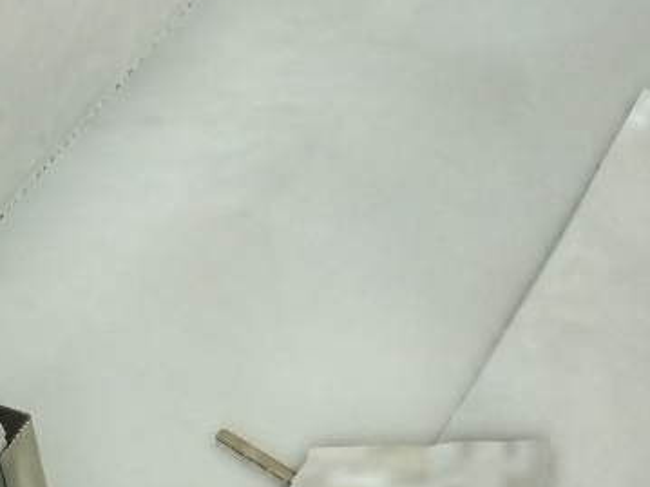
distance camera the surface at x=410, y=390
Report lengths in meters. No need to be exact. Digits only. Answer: 0.85
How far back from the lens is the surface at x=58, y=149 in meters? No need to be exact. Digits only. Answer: 0.99
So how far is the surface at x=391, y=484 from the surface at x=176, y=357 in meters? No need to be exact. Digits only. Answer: 0.12
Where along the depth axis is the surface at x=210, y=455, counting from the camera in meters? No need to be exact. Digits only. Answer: 0.83
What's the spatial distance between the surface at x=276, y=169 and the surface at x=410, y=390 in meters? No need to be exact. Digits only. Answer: 0.16
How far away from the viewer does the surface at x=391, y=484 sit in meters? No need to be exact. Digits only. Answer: 0.80
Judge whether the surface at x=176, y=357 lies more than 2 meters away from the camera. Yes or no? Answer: no
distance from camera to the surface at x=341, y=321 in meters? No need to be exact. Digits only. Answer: 0.88
